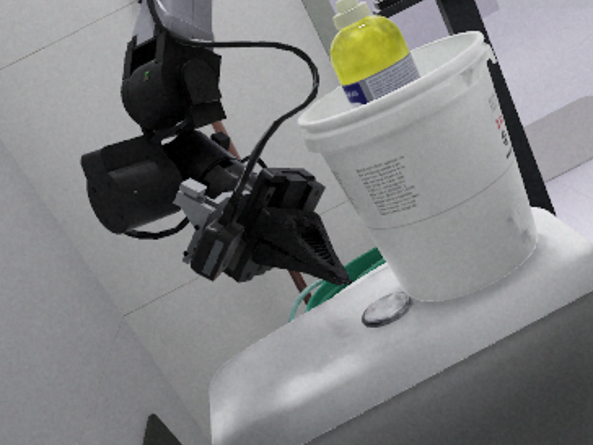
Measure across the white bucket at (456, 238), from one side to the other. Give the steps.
Actual size ≈ 13.7 cm
Opposite edges: (357, 214), (509, 138)
Size in the image = √((509 - 357)² + (214 - 138)²) = 170 px
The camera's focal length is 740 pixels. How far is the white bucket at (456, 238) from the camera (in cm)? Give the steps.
Depth = focal length · actual size / size in the image = 740 · 13.7 / 170 = 59.6 cm
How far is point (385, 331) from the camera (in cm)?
62.3
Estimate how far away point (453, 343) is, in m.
0.601
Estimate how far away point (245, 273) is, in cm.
63.8
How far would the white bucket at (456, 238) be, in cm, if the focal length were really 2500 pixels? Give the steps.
Depth = focal length · actual size / size in the image = 2500 · 13.7 / 170 = 201.5 cm
